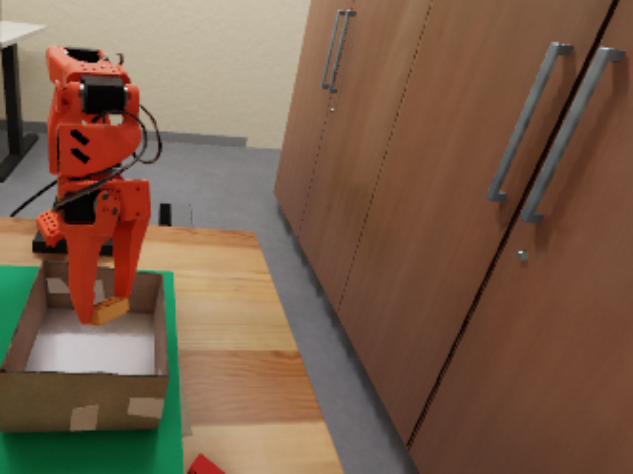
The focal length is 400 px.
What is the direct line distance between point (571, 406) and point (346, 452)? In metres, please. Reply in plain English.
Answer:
They're about 0.6 m apart.
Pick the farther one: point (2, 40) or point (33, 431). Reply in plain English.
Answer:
Point (2, 40), I'd say.
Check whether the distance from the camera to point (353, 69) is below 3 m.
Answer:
yes
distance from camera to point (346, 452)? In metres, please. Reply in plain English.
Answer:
I'd estimate 1.2 m.
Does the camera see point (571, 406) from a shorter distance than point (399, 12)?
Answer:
yes
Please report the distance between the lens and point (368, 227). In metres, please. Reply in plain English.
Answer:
1.3 m or so.
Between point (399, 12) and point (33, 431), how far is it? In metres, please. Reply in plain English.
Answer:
1.2 m
